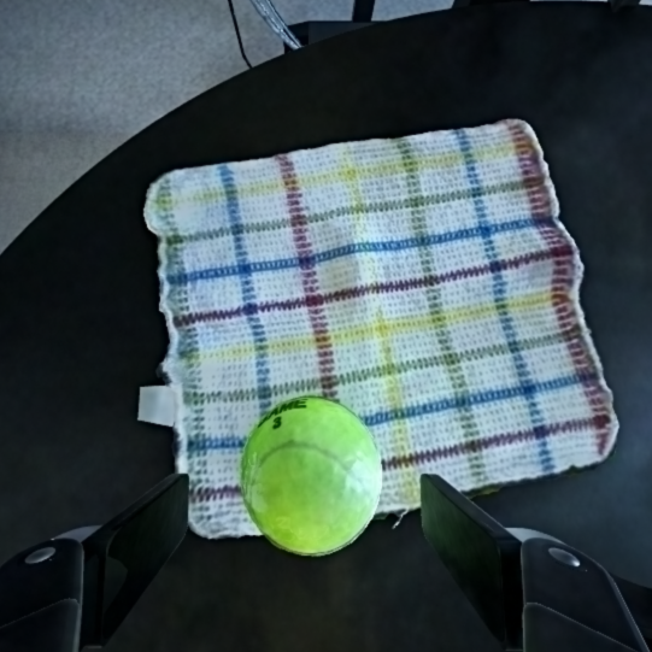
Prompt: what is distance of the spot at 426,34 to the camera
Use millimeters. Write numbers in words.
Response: two hundred twenty-four millimetres

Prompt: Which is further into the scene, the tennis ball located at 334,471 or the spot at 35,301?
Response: the spot at 35,301

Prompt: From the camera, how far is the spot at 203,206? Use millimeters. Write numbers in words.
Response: one hundred seventy-one millimetres

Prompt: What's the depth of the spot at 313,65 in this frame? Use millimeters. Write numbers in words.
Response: two hundred nine millimetres

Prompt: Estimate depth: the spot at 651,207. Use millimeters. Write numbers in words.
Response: two hundred eight millimetres

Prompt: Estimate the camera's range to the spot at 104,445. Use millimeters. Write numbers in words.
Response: one hundred thirty-six millimetres

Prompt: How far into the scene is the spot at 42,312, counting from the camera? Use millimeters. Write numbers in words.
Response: one hundred fifty millimetres

